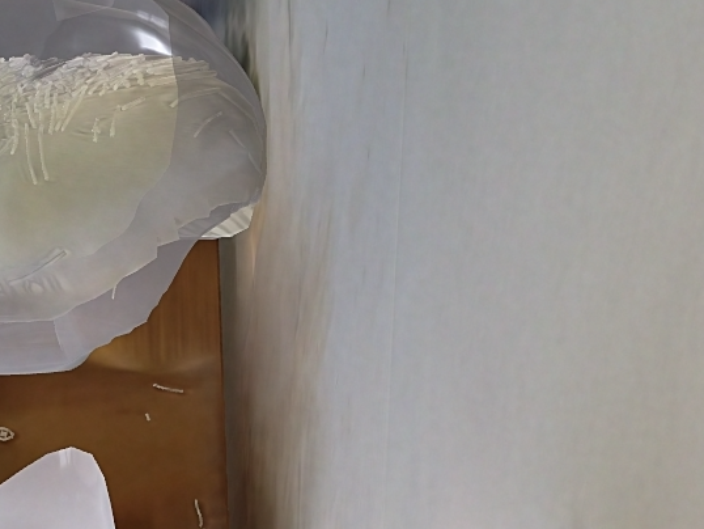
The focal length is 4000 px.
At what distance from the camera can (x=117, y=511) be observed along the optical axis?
196.1cm

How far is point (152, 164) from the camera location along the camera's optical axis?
2002mm

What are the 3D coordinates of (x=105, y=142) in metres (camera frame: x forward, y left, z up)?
(2.005, 0.124, 0.061)

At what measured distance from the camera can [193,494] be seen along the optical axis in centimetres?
197.8

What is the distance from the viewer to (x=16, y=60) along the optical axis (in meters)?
2.06

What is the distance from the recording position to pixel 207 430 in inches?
78.95

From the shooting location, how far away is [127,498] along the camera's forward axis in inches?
77.47

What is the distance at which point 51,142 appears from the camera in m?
2.00

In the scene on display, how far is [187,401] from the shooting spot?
2014 mm

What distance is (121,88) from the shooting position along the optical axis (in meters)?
2.04

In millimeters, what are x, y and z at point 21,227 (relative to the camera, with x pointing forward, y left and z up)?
(1958, 162, 18)

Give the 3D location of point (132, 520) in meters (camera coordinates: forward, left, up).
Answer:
(1.960, 0.108, -0.126)
